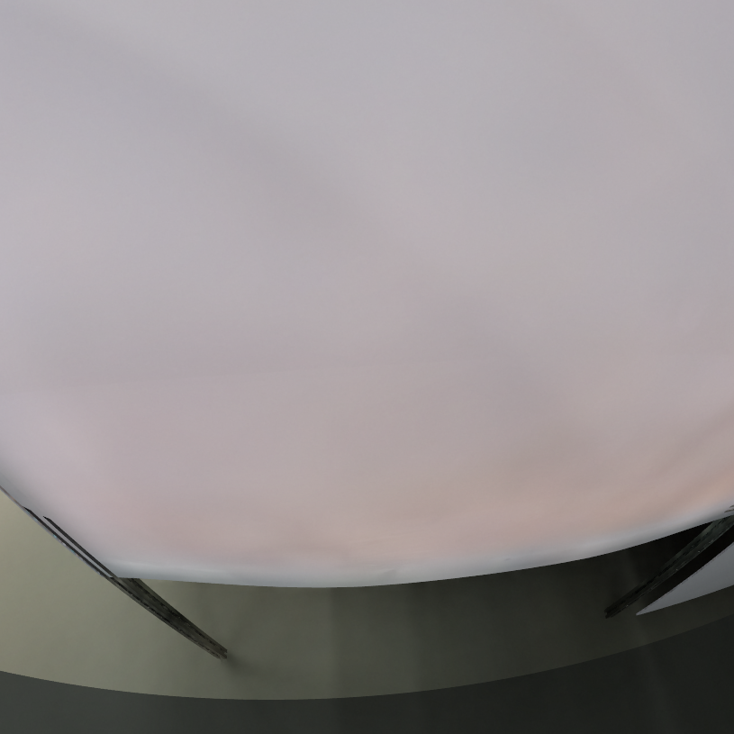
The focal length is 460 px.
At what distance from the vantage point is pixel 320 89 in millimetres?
200

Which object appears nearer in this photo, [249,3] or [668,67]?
[249,3]

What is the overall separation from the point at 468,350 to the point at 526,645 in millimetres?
1208

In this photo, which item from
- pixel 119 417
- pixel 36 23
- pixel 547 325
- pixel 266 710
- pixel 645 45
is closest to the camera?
pixel 36 23

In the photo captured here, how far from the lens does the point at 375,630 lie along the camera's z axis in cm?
116.8

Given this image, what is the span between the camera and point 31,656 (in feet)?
3.323

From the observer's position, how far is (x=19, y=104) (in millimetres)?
172

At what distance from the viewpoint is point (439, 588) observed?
1263mm

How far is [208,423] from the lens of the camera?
0.353 metres

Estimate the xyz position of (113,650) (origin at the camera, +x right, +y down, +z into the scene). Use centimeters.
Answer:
(-78.6, 86.2, 107.3)

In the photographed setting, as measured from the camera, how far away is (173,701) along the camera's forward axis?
0.979 metres

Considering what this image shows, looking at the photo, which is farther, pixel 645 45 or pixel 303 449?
pixel 303 449

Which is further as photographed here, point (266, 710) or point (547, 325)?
point (266, 710)

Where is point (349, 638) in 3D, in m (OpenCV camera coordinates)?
(-0.037, 0.773, 1.149)

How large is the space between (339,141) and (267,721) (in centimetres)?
132.7

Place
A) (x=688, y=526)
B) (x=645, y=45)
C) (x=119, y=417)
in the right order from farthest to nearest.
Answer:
1. (x=688, y=526)
2. (x=119, y=417)
3. (x=645, y=45)

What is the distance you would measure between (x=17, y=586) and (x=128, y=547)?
50.20 inches

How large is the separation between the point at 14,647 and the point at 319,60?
1.806 metres

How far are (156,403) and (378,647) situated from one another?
3.684 ft

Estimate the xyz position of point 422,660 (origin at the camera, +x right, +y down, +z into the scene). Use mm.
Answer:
(176, 815, 1099)

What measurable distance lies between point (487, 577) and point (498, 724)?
1.507 ft

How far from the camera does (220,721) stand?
3.109 ft

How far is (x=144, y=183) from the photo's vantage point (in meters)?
0.220
